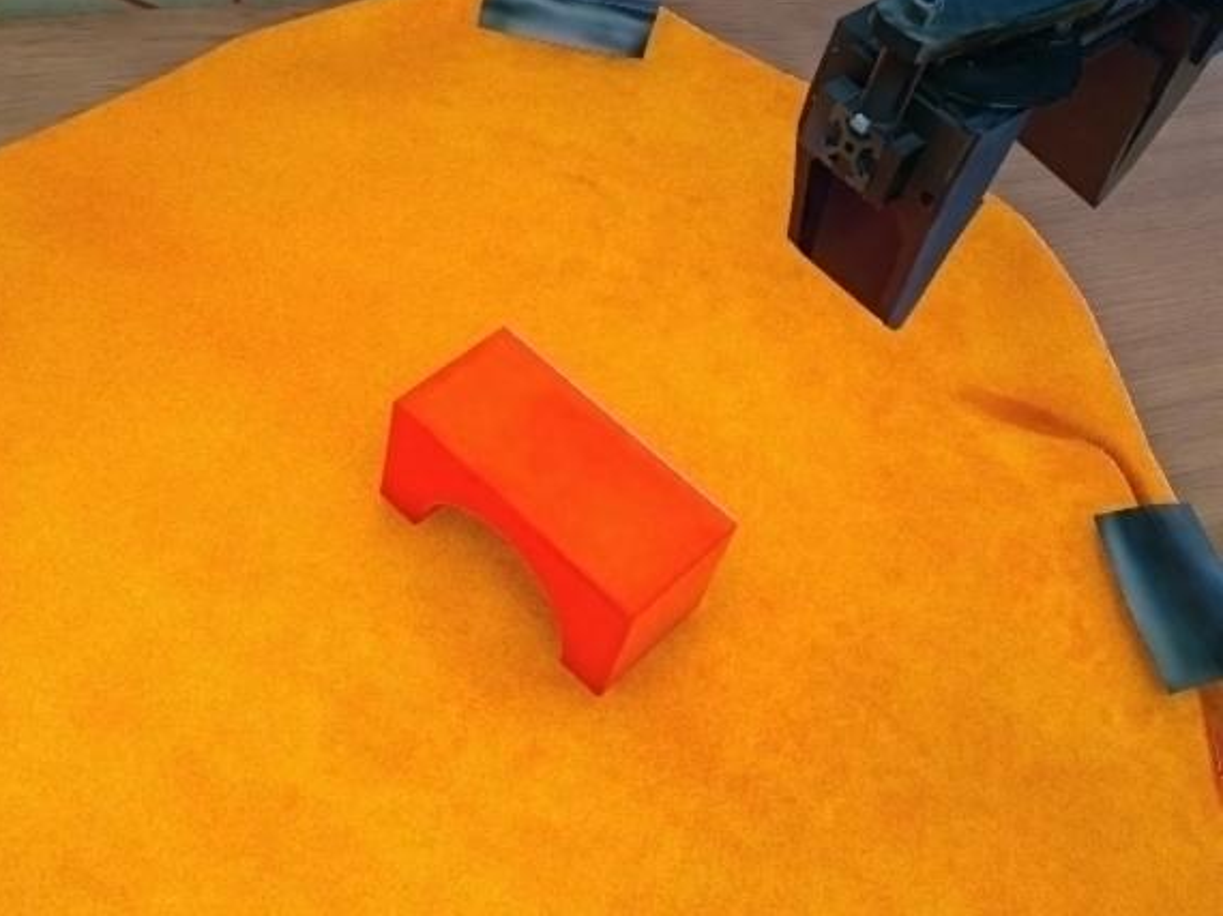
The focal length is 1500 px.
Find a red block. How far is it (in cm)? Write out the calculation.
Position in the image: (537, 485)
Edge pixels: (422, 381), (680, 621)
Apparent size = √((680 - 422)² + (621 - 381)²) = 352 px
True size ≈ 6.3 cm
Distance from the camera = focal length · true size / apparent size = 1500 · 6.3 / 352 = 26.8 cm
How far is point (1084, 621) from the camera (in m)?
0.294
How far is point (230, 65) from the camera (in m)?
0.353
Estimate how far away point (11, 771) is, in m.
0.242
